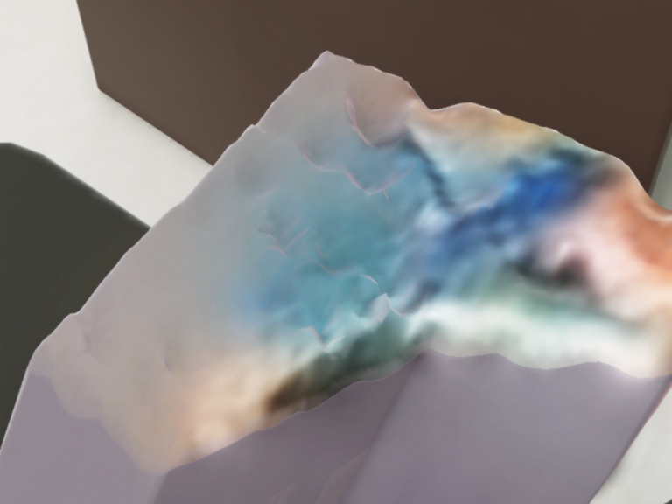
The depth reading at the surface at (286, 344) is 30.8 cm.
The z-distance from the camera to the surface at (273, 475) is 31.1 cm.
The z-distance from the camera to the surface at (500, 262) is 29.9 cm.
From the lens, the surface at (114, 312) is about 32.6 cm away.
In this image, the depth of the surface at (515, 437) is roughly 29.5 cm.
